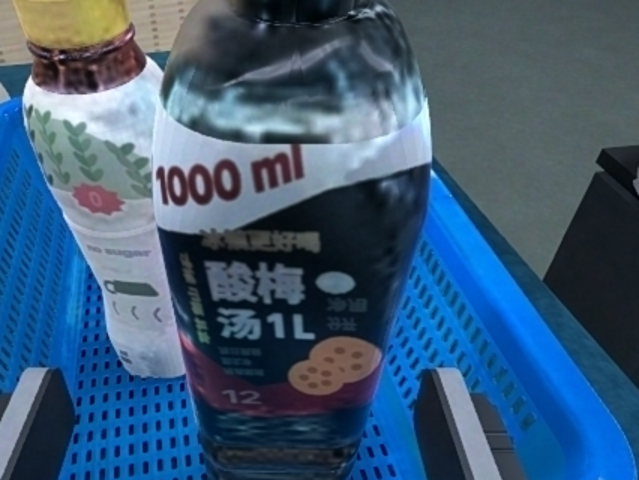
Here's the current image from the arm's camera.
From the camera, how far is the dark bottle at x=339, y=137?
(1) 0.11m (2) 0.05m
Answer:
(1)
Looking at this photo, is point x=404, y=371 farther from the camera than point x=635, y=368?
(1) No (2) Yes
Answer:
(1)
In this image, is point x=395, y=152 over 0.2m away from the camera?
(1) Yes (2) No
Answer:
(2)
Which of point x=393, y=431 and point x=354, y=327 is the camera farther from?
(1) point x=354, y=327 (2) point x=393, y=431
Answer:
(2)
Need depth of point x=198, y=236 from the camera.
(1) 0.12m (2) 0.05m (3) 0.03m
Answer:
(1)
